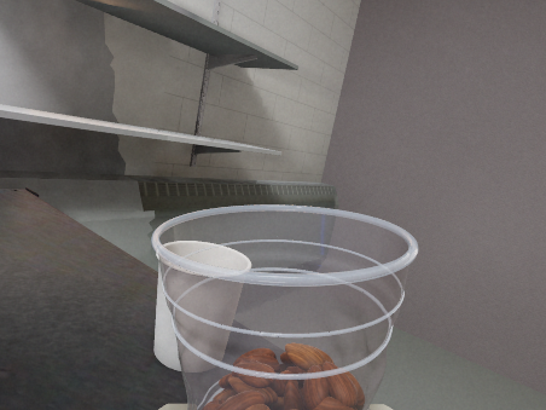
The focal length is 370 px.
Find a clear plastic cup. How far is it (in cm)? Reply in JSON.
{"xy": [276, 388], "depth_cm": 10.7}
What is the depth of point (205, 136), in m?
1.636
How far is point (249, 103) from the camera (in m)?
1.799
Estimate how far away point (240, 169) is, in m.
1.880
